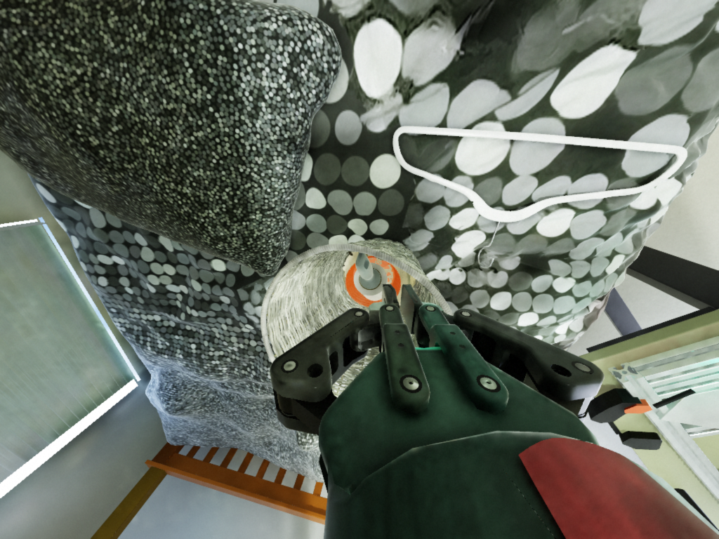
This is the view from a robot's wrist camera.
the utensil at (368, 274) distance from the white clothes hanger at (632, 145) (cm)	44.7
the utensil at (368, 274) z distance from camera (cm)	30.7
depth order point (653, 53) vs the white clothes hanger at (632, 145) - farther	white clothes hanger at (632, 145)
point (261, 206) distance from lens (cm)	39.6
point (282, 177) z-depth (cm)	37.9
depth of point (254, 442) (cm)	105.8
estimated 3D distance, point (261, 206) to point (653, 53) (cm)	60.5
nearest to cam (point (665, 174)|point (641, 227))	point (665, 174)
